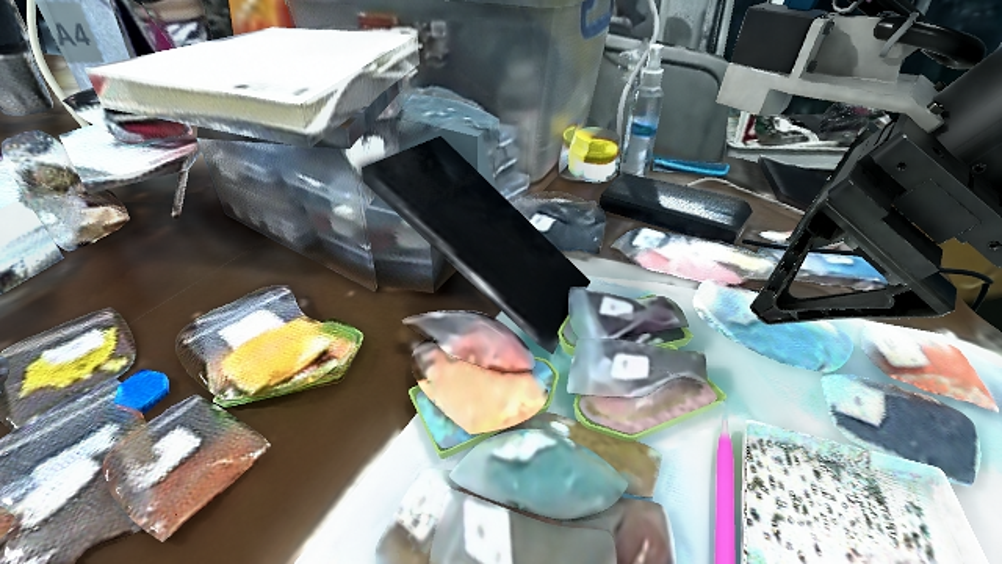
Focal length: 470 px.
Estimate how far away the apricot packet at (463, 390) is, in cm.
25.4
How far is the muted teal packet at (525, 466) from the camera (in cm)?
20.8
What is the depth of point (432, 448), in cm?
23.0
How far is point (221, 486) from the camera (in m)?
0.21
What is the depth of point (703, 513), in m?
0.20
